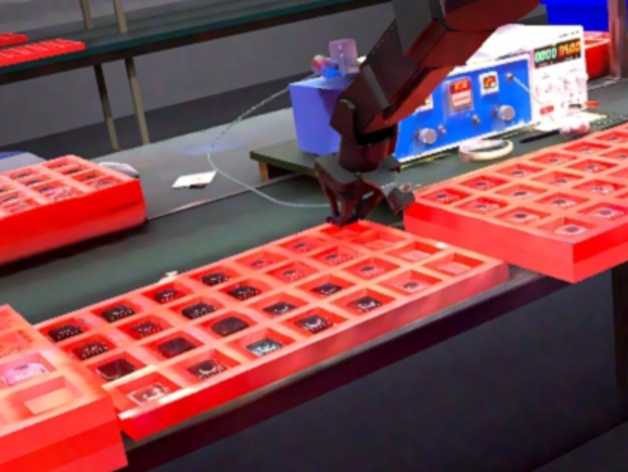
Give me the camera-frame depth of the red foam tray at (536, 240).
around 1.25 meters
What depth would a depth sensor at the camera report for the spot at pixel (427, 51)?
around 1.11 meters
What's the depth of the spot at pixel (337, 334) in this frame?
around 1.12 meters
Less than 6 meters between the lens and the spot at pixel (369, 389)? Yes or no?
yes
